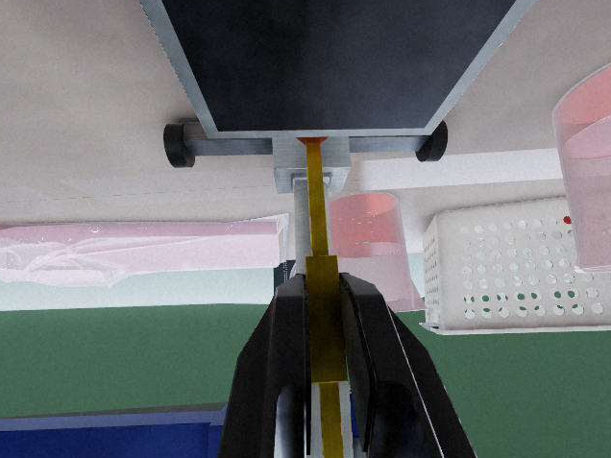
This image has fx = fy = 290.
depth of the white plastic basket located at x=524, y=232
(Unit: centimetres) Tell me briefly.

About 31.6 cm.

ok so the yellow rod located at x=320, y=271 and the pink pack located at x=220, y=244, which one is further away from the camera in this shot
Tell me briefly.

Probably the pink pack.

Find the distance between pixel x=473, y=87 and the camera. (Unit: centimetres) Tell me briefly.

15.5 cm or so.

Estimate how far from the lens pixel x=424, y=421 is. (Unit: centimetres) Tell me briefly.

Somewhere near 4.4 cm.

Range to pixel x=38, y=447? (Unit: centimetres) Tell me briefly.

About 9.4 cm.

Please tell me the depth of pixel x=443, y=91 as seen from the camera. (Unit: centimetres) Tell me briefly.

7.8 cm.

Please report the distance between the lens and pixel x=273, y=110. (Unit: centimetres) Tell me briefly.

Estimated at 8.2 cm.

